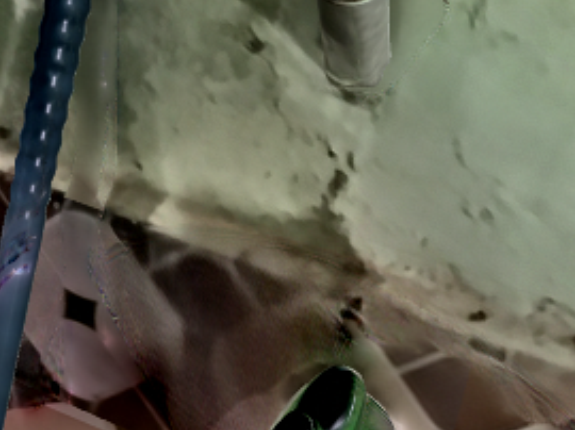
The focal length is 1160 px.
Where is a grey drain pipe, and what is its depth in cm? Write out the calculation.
Pixel: (354, 26)
Edges: (319, 17), (389, 13)
Size in the image = √((389 - 319)² + (17 - 13)²) = 70 px
True size ≈ 3.9 cm
Depth = focal length × true size / size in the image = 1160 × 3.9 / 70 = 64.6 cm
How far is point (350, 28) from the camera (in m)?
0.639
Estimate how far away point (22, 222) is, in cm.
75.6
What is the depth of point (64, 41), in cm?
73.6
